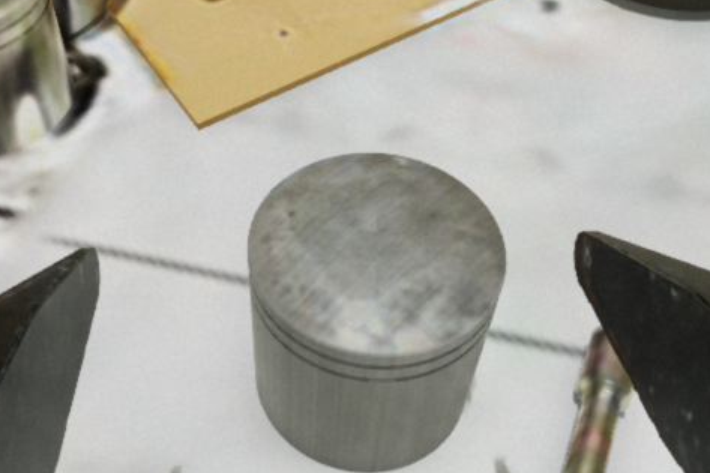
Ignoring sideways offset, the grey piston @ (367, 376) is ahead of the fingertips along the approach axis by 23 millimetres.
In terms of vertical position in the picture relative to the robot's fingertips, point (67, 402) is further down.
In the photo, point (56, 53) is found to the left of the gripper.
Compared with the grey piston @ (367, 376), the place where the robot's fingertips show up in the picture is higher.
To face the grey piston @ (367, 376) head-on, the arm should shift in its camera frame down.
